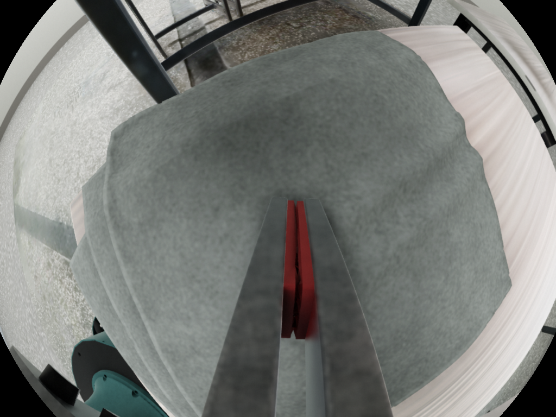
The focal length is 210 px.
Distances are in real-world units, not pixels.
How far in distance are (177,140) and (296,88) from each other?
0.177 ft

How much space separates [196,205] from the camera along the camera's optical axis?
74 mm

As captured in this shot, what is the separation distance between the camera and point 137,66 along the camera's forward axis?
0.611ft

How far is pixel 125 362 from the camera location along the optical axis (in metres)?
0.23

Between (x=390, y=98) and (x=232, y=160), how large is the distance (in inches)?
2.89

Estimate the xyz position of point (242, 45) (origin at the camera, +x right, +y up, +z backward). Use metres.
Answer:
(-0.136, 0.632, -0.636)

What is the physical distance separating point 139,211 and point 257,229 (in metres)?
0.05

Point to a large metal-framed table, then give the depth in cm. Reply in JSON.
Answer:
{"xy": [158, 87], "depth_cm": 24.0}

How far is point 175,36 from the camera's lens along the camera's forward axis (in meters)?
0.69

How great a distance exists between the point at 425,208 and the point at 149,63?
32.8 centimetres

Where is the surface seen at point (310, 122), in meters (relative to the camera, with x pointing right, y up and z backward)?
(0.013, 0.033, -0.075)

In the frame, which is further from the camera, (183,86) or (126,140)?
(183,86)

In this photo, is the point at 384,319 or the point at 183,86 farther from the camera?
the point at 183,86

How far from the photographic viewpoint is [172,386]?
6.6 cm

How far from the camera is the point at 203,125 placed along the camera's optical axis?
7.7cm

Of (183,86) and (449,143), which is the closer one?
(449,143)

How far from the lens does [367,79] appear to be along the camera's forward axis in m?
0.07

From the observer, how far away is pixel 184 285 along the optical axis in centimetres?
7.1
